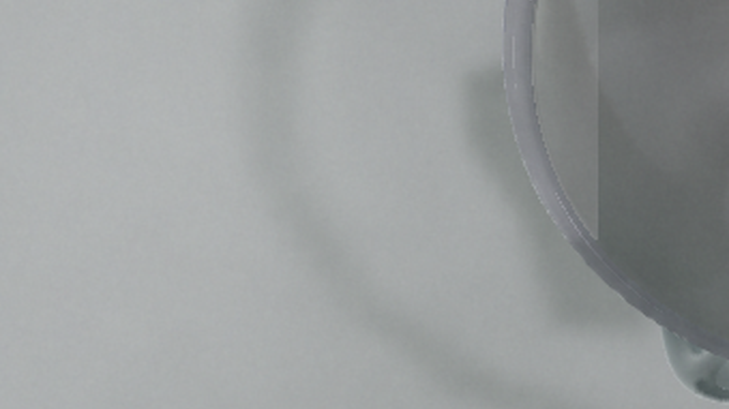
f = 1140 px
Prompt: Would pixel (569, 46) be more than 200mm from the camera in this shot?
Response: no

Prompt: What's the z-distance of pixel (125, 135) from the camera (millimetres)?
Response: Roughly 234mm.

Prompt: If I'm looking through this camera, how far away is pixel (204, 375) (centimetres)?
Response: Maybe 27.6cm.

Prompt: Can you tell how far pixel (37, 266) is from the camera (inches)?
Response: It's roughly 10.3in from the lens.

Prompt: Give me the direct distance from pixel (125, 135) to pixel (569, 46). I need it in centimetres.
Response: Roughly 13.1cm.

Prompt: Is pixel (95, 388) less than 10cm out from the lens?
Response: no

